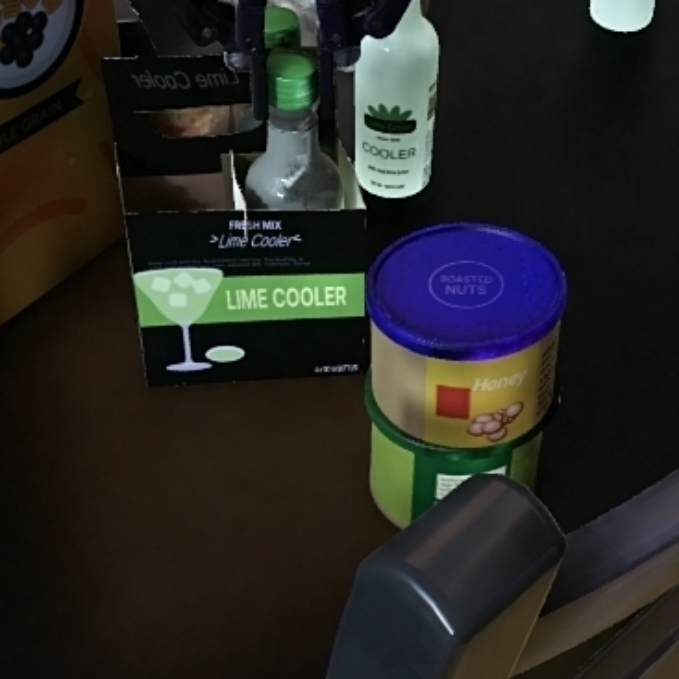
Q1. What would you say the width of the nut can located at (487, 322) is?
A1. 81 millimeters

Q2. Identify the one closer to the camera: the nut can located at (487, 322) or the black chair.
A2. the black chair

